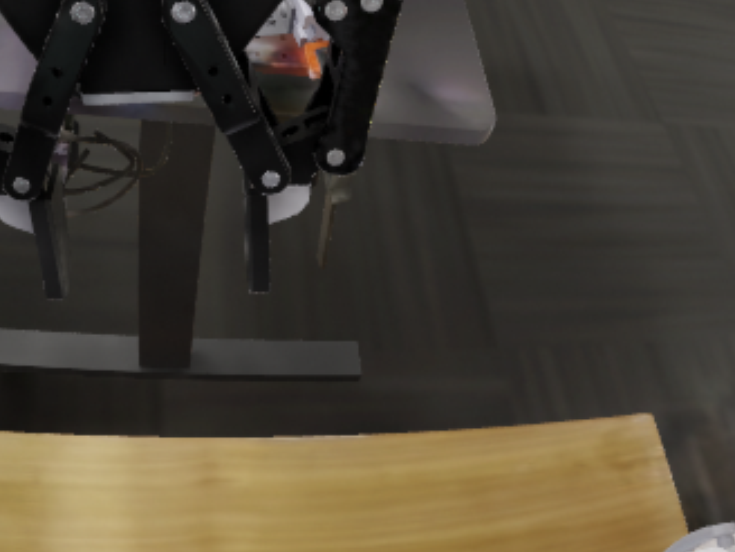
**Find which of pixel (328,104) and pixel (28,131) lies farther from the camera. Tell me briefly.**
Pixel (328,104), I'd say.

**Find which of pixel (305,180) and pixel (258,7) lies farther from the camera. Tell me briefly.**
Pixel (305,180), I'd say.

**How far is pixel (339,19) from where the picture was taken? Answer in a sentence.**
It's roughly 8.5 inches from the lens.

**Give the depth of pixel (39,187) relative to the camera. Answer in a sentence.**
The depth is 9.1 inches.

